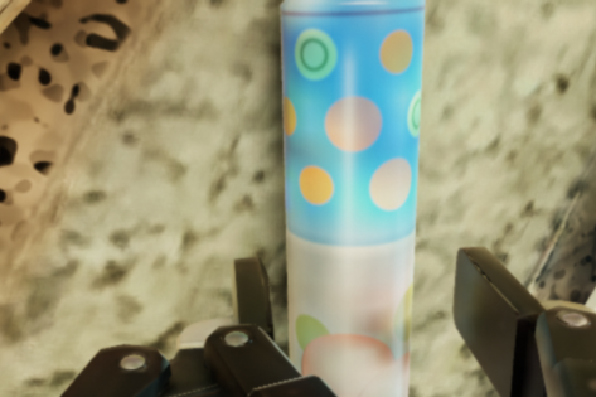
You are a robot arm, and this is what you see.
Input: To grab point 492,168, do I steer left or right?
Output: I'm going with right.
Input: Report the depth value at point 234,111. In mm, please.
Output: The depth is 168mm.
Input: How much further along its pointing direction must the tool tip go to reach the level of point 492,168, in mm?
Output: Roughly 43mm.
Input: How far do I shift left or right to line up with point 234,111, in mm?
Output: I'd say 31mm left.
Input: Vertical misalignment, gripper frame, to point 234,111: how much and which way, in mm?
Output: You need 41mm up.
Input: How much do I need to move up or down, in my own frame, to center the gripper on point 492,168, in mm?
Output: Moving 17mm up aligns it.
